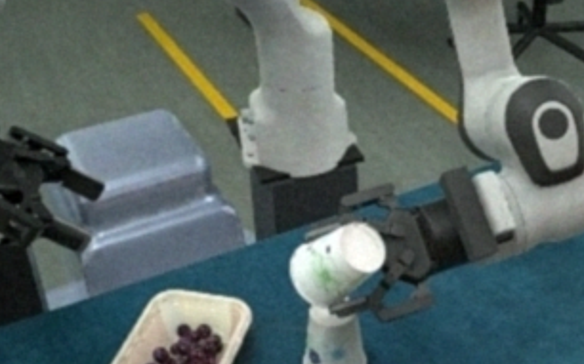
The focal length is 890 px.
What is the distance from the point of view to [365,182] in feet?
8.790

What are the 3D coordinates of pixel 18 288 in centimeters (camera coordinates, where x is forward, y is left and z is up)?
(130.7, 38.9, -15.3)

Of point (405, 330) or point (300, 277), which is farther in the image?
point (405, 330)

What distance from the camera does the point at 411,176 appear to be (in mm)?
2691

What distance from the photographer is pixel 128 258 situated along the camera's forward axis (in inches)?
53.22

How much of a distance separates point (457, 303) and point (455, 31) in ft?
1.142

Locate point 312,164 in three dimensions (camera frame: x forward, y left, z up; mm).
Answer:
(1362, -32, 26)

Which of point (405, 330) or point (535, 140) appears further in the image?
point (405, 330)

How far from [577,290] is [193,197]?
59.7 centimetres

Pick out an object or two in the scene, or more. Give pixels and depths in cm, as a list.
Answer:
- white paper cup (333, 279): 86.8 cm

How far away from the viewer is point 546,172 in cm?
88.0

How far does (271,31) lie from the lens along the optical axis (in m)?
1.246

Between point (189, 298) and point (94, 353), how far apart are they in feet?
0.429

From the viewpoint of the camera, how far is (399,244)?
91.3cm

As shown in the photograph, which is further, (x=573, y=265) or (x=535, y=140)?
(x=573, y=265)

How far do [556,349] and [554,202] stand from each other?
9.03 inches

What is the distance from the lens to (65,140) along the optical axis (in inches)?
56.69

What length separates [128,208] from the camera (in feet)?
4.437
